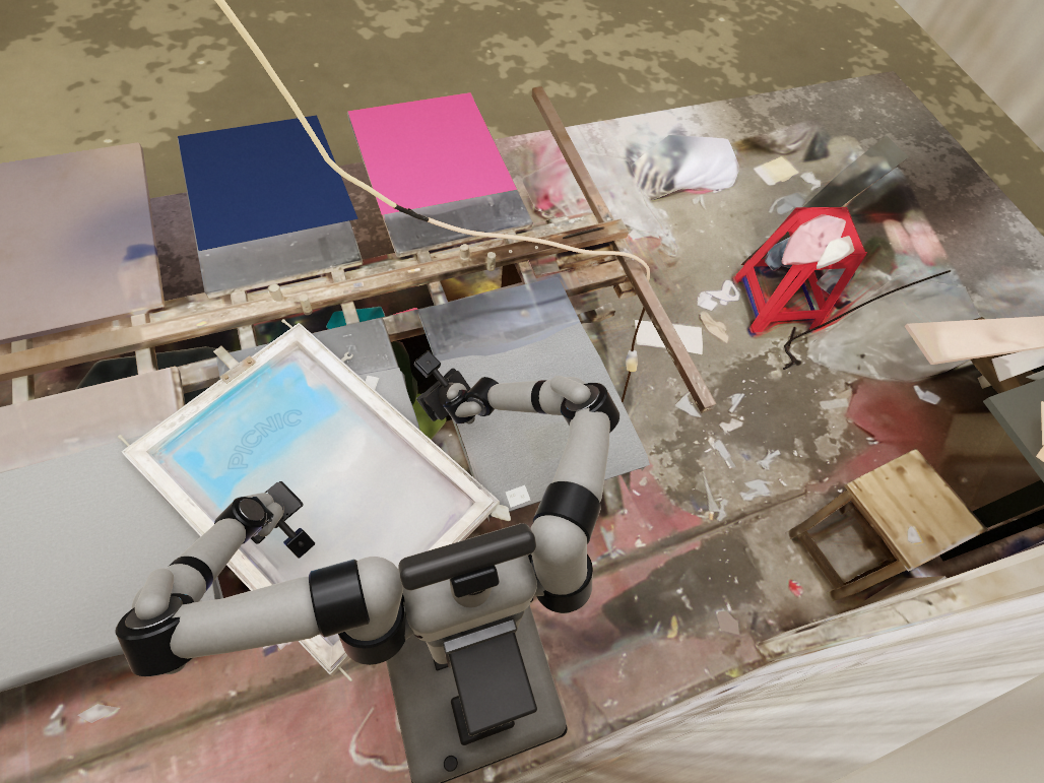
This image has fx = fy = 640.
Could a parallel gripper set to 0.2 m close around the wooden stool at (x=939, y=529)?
No
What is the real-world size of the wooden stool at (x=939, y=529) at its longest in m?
0.53
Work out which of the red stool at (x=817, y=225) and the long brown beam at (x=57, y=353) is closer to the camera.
long brown beam
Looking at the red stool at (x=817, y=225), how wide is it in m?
0.41
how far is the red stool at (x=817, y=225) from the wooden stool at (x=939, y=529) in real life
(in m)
1.26
